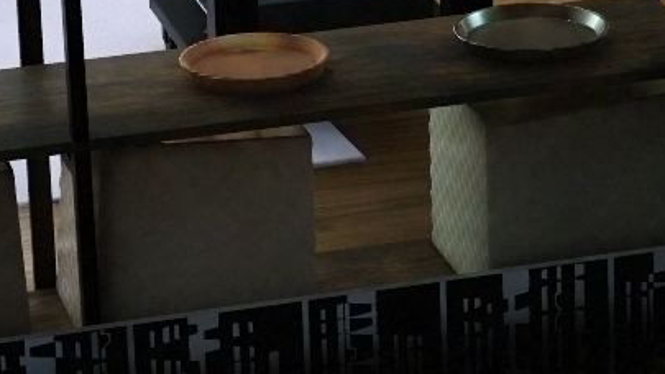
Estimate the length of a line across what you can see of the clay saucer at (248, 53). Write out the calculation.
True size ≈ 18.9 cm
Edge pixels: (180, 63), (326, 63)
Size in pixels = 326 - 180 = 146 px
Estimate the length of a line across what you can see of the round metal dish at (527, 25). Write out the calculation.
True size ≈ 20.0 cm
Edge pixels: (455, 34), (607, 34)
Size in pixels = 607 - 455 = 152 px
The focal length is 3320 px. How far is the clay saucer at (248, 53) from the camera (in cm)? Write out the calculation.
Distance = focal length · true size / size in pixels = 3320 · 18.9 / 146 = 429.8 cm
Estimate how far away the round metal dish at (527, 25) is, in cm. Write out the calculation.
Distance = focal length · true size / size in pixels = 3320 · 20.0 / 152 = 436.8 cm
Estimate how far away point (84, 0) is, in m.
5.982
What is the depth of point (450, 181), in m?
4.439
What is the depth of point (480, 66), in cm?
428.8
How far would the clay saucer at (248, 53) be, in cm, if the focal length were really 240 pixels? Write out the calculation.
Distance = focal length · true size / size in pixels = 240 · 18.9 / 146 = 31.1 cm
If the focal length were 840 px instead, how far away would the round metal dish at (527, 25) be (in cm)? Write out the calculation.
Distance = focal length · true size / size in pixels = 840 · 20.0 / 152 = 110.5 cm
